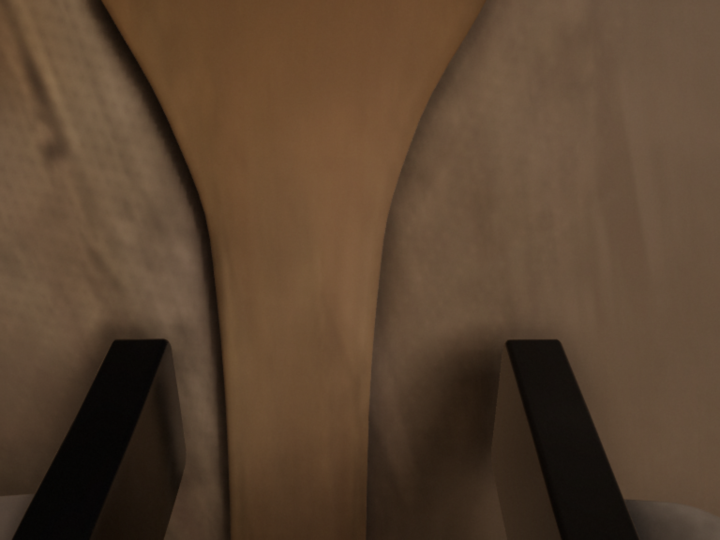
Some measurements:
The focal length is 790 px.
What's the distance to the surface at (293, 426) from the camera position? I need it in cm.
11.4 centimetres

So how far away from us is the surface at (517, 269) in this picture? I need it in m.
0.109 metres

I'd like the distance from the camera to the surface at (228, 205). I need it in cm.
9.8 centimetres

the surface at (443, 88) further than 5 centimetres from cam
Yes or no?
yes

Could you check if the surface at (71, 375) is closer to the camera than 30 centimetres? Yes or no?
yes

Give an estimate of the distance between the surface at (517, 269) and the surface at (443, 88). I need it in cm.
2.8 centimetres

